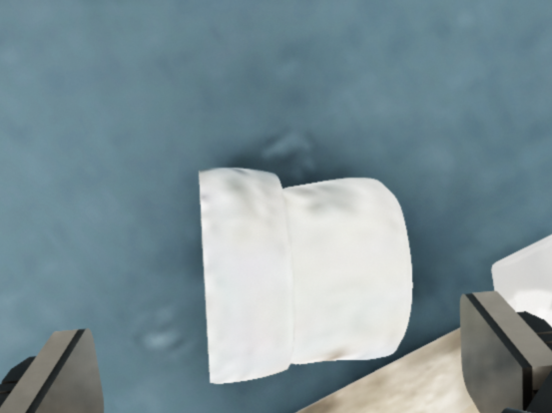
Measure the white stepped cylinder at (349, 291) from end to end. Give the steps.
True size ≈ 4.5 cm
Edge pixels: (344, 178), (353, 360)
Size in the image = √((353 − 344)² + (360 − 178)²) = 182 px
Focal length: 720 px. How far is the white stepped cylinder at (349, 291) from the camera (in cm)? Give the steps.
Distance = focal length × true size ÷ size in the image = 720 × 4.5 ÷ 182 = 17.8 cm
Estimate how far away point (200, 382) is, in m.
0.23
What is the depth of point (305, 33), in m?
0.20
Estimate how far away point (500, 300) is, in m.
0.14
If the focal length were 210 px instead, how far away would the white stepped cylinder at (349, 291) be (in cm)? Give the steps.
Distance = focal length × true size ÷ size in the image = 210 × 4.5 ÷ 182 = 5.2 cm
